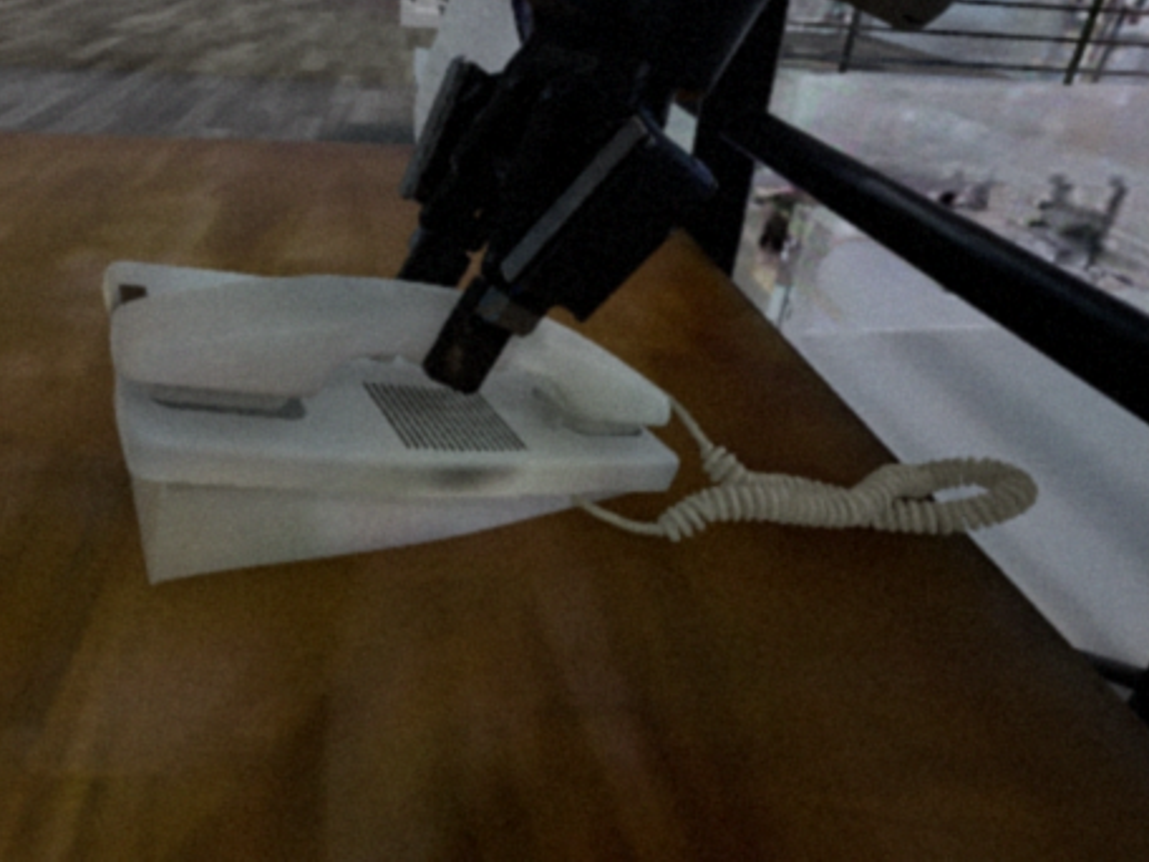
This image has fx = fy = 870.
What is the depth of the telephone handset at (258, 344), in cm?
26.5
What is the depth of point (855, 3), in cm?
29.7
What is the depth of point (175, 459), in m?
0.257
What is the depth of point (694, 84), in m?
0.283
